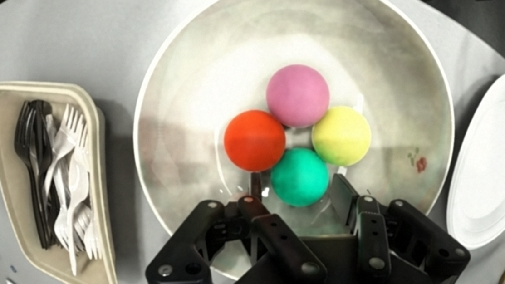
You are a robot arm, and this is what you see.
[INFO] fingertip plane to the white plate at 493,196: 16mm
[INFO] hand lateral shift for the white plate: right 291mm
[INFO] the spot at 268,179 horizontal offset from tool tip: left 19mm
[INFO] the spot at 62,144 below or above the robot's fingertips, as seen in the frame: above
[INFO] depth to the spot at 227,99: 153mm
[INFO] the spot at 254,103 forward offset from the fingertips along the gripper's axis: 12mm
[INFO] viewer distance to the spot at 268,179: 181mm
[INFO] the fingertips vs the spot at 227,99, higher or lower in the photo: lower
